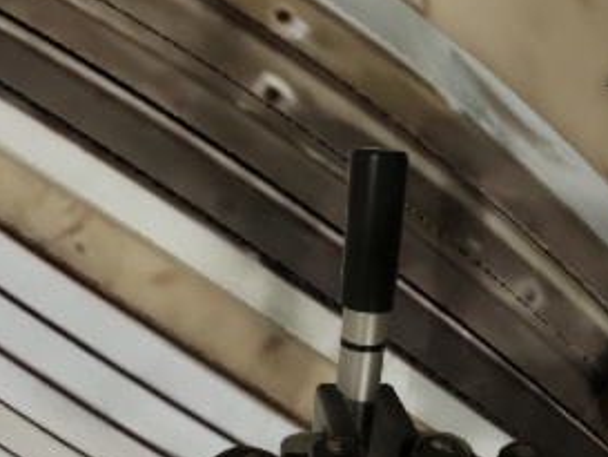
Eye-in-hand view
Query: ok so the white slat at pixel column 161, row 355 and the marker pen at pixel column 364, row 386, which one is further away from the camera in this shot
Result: white slat
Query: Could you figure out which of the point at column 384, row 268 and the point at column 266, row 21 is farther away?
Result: point at column 266, row 21
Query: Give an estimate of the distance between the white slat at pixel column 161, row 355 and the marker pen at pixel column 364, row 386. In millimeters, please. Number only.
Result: 108
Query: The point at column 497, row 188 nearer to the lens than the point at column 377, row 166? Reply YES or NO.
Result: NO
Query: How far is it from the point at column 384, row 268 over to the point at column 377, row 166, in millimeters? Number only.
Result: 26
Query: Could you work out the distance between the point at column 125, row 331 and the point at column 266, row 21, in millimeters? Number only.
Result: 133
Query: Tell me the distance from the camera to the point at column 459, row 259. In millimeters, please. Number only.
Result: 233
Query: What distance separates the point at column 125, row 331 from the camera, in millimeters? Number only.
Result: 228
